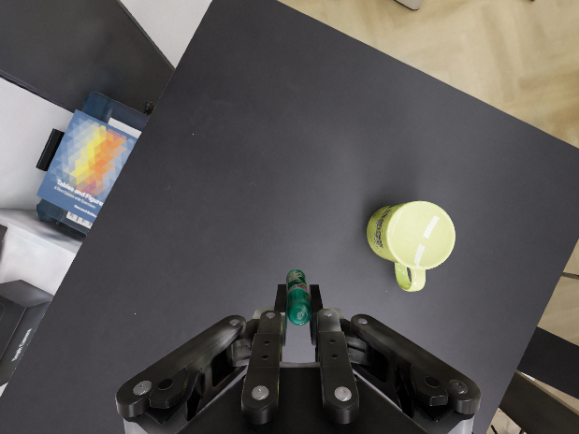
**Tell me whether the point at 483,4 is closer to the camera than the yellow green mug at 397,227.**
nope

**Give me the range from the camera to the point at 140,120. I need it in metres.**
0.718 m

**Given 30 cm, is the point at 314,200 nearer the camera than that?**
nope

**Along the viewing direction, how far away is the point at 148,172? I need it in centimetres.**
43.6 cm

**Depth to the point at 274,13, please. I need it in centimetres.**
43.5 cm

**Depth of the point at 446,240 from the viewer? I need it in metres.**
0.321 m

